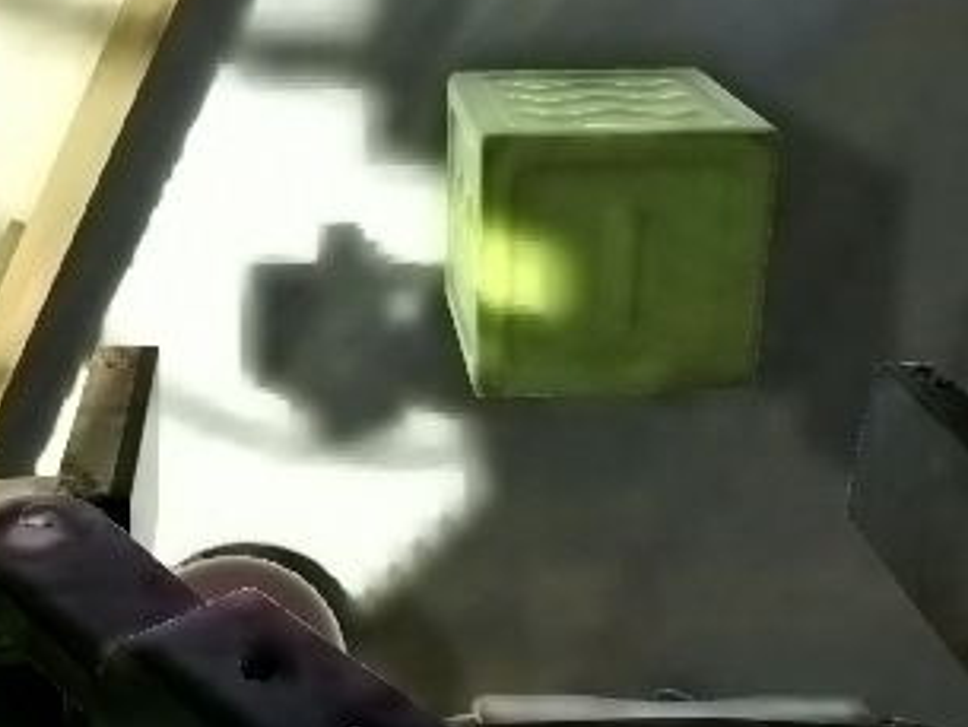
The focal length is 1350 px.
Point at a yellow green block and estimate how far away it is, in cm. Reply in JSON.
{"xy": [591, 246], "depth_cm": 25.3}
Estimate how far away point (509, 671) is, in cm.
34.9
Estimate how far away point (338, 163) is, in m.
0.300
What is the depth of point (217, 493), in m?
0.326
